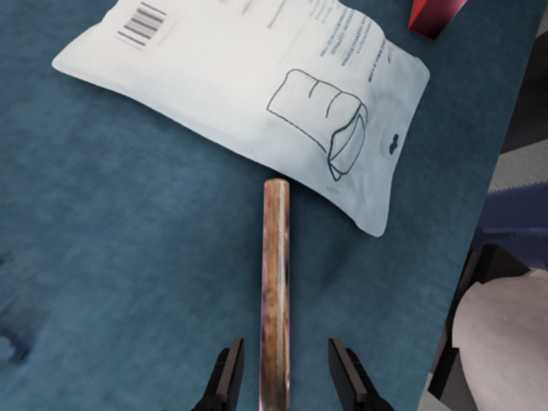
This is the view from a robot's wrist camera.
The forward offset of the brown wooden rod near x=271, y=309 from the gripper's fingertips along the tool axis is 0.024 metres.
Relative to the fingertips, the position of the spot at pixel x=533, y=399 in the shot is lower.
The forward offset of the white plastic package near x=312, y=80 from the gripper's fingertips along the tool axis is 0.043 metres.
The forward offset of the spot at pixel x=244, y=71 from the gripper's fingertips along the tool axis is 0.037 metres.
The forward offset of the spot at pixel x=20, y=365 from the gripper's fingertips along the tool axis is 0.016 metres.
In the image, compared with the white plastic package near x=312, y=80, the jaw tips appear lower.
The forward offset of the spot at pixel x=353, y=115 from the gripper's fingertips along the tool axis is 0.043 metres.
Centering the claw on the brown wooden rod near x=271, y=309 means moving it 0.010 metres left and 0.016 metres up.
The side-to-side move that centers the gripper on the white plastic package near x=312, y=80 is 0.027 metres right.
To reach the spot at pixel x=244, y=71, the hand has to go left.
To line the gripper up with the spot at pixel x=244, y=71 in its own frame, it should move 0.034 metres left and 0.215 metres up.
